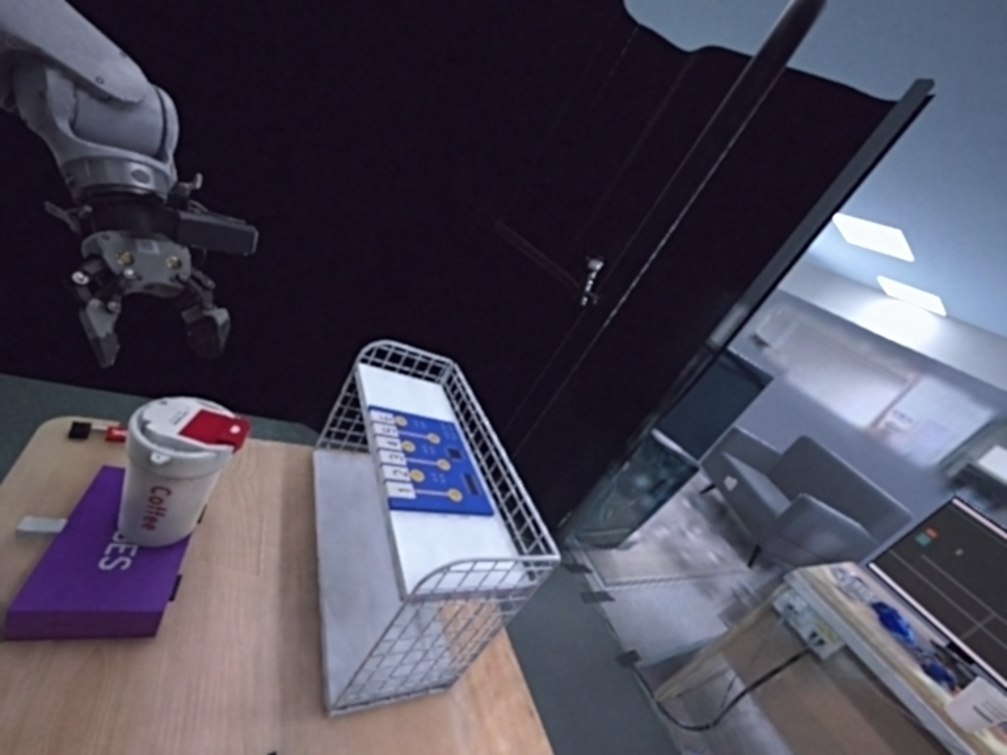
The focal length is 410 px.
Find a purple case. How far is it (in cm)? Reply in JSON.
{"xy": [84, 602], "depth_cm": 37.4}
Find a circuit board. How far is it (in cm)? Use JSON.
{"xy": [445, 481], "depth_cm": 51.4}
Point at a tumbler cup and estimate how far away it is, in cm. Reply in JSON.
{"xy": [160, 507], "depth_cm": 41.1}
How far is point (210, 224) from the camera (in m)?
0.352
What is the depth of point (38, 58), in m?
0.340
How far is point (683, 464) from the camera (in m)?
1.849
